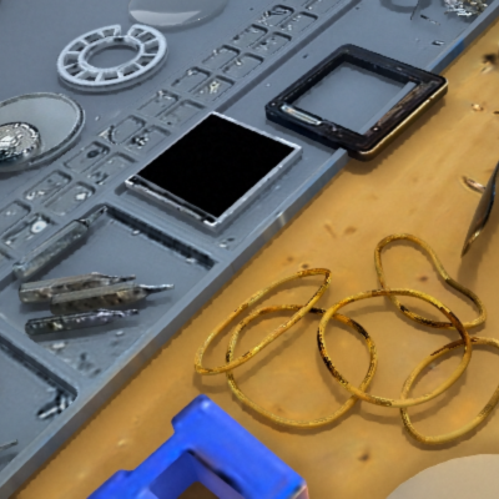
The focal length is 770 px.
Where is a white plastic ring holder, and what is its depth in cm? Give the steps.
Location: (69, 80)
Edge pixels: (57, 71), (167, 43)
Size in the image = √((167 - 57)² + (71 - 43)²) = 114 px
Actual size ≈ 3.7 cm
Distance = focal length × actual size / size in the image = 770 × 3.7 / 114 = 25.0 cm
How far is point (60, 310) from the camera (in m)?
0.176
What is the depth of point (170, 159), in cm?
21.1
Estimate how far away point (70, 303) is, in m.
0.175
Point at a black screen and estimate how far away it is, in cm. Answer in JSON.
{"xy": [238, 160], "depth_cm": 20.7}
